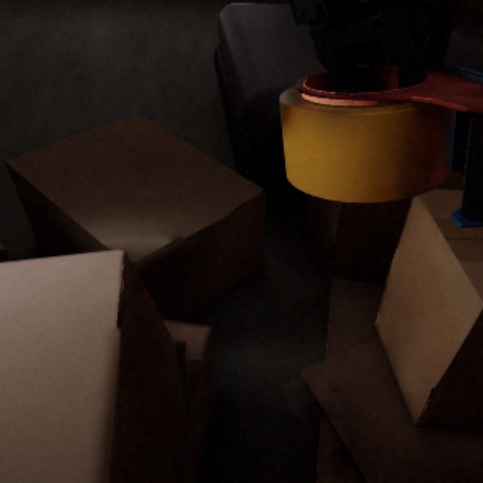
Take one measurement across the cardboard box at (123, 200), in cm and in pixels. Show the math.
Physical span ≈ 30.8 cm
Edges: (37, 149), (248, 276)
Span in pixels = √((248 - 37)² + (276 - 149)²) = 246 px
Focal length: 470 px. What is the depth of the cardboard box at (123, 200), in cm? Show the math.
Depth = focal length × physical span / span in pixels = 470 × 30.8 / 246 = 58.8 cm
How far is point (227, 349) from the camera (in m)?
0.540
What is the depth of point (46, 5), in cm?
142.6
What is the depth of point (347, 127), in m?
0.240
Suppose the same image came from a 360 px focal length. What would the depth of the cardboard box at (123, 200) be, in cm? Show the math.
Depth = focal length × physical span / span in pixels = 360 × 30.8 / 246 = 45.1 cm
